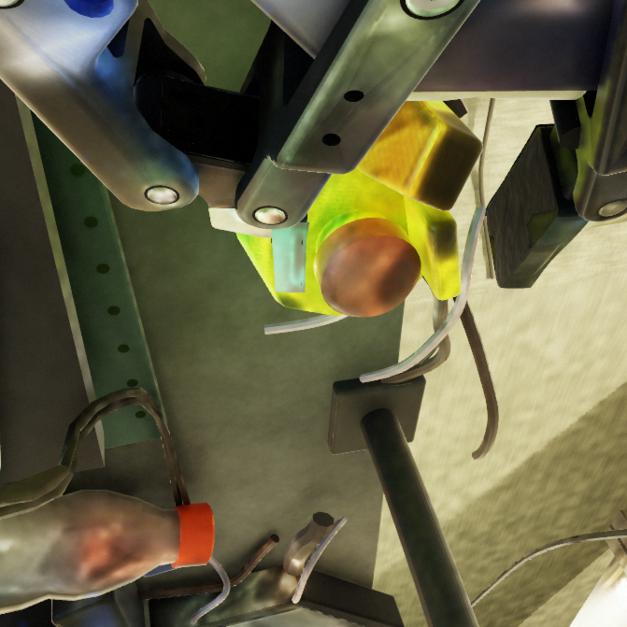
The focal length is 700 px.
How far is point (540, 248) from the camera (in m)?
0.142
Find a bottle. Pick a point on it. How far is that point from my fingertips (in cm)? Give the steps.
Where the fingertips would meet: at (395, 256), depth ≈ 16.9 cm
Bottle: at (3, 554), depth ≈ 37.3 cm
Forward = object depth − fingertip depth = 37.3 − 16.9 = 20.4 cm
Right of the fingertips ≈ -17.6 cm
Down from the fingertips ≈ 15.6 cm
Distance = √(forward² + right² + down²) = √(20.4² + (-17.6)² + 15.6²) = 31.1 cm
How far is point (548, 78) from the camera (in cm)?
9.4
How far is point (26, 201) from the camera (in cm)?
23.6
